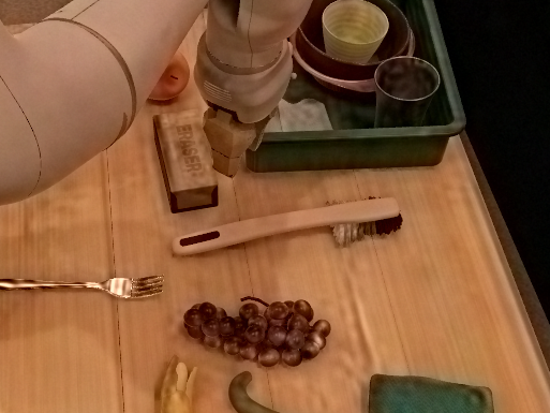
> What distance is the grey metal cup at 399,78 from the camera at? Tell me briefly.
Looks like 1204 mm.
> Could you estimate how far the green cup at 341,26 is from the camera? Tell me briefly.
1288 mm, roughly.
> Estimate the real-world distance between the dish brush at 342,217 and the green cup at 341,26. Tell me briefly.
Looks like 311 mm.
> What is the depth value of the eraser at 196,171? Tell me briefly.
Estimated at 1127 mm.
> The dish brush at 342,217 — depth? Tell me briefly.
Maybe 1102 mm.
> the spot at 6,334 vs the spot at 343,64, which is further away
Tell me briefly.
The spot at 343,64 is further.
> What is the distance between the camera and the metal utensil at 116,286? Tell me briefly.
I'd estimate 1061 mm.
